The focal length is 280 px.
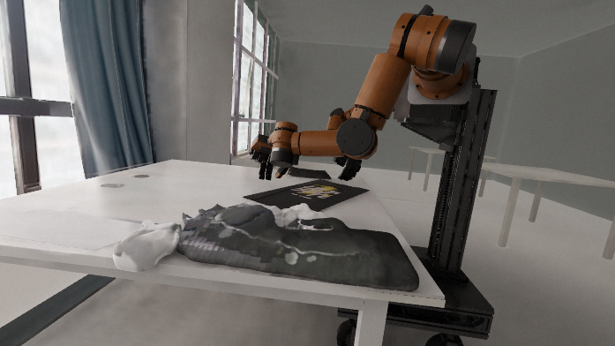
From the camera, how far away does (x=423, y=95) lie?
97.4 cm

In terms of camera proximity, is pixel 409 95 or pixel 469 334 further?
pixel 469 334

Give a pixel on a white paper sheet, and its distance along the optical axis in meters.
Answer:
[101,236], 0.661 meters

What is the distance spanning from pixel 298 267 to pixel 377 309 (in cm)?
19.2

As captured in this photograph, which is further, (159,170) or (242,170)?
(242,170)

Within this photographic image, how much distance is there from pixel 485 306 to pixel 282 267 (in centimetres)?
97.4

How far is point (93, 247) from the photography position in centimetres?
60.5

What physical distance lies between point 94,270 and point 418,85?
107.9 cm

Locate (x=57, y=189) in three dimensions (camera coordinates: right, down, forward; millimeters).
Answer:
(-881, 58, 988)

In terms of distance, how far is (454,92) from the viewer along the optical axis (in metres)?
0.926

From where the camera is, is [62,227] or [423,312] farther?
[423,312]

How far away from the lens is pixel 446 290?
1.171 meters

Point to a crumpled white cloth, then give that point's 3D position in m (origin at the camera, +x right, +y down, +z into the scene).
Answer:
(153, 247), at (-0.304, 0.148, 0.552)

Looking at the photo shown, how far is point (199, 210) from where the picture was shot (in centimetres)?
79.5

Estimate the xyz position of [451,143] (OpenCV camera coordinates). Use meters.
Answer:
(0.610, -0.124, 1.174)

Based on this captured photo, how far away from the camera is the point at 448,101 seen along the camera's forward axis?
0.943m

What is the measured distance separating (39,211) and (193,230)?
501 mm

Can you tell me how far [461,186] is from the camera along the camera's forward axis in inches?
47.12

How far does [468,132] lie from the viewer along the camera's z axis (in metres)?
1.157
